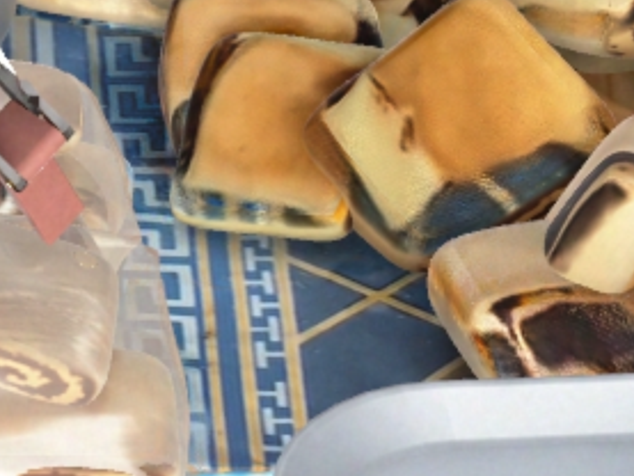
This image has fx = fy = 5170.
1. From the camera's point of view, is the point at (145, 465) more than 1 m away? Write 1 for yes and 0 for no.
1
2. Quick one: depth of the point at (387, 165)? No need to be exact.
2.5 m
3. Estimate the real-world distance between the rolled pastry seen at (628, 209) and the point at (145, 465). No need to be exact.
0.3 m
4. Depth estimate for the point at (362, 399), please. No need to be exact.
2.2 m
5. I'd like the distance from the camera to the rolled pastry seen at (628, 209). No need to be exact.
2.3 m
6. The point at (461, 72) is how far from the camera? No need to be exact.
2.5 m
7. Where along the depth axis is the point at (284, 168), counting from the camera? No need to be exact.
2.5 m
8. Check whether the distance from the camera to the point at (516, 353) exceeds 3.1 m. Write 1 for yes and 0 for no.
0
